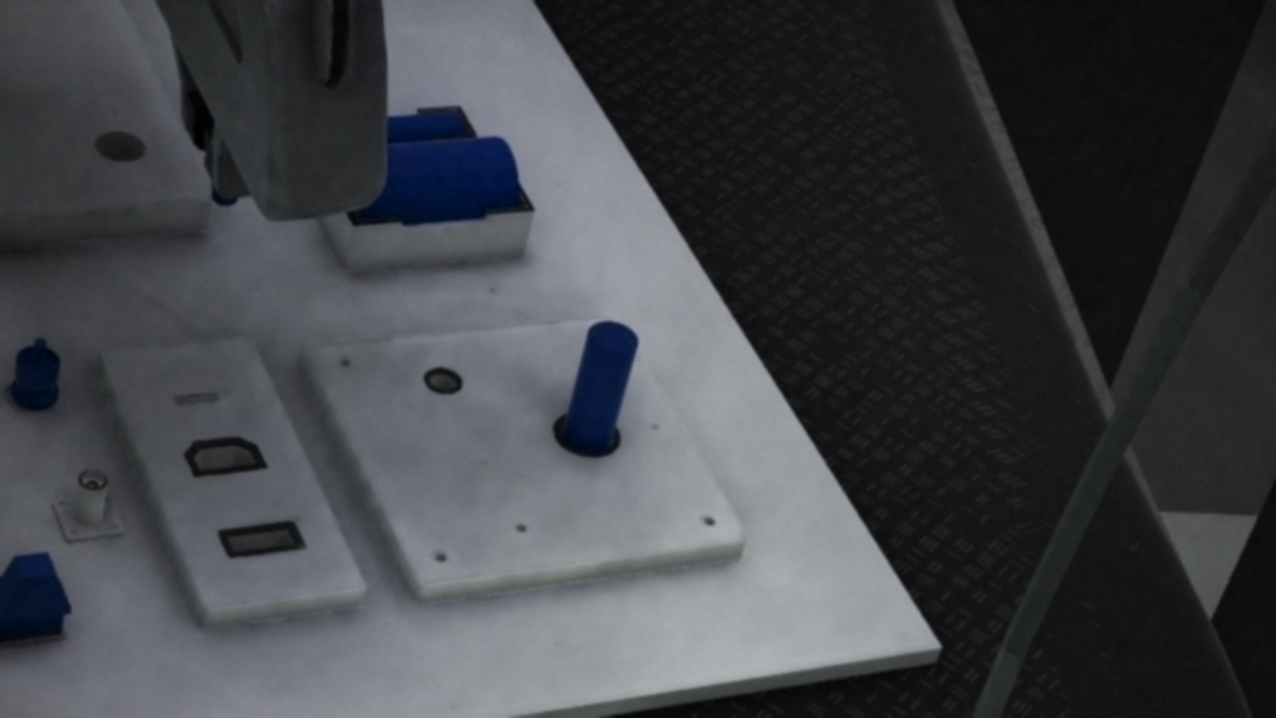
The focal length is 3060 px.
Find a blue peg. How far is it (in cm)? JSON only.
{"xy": [598, 424], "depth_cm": 95.8}
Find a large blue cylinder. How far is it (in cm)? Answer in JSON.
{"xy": [457, 172], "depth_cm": 102.7}
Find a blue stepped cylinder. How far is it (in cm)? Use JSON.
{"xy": [45, 371], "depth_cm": 92.9}
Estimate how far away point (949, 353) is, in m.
1.070
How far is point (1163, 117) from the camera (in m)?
1.555
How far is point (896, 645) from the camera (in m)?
0.938
